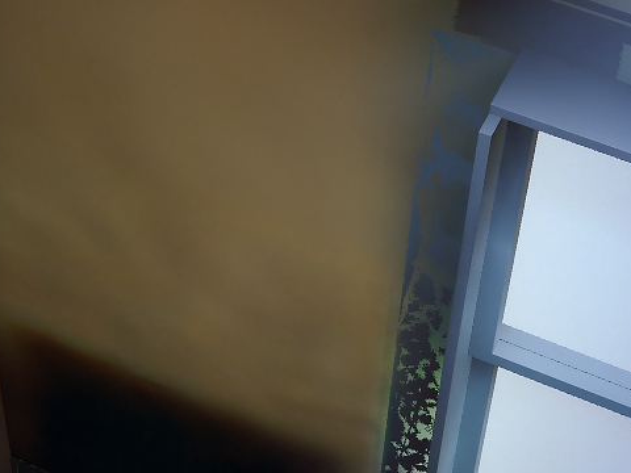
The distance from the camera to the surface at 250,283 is 3.52 m.
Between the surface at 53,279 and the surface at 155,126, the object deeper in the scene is the surface at 53,279.
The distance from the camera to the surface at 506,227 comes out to 2.94 m.
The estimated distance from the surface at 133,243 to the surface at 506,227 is 0.92 m.
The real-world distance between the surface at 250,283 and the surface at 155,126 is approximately 0.39 m.
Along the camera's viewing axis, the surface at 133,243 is 3.60 m out.
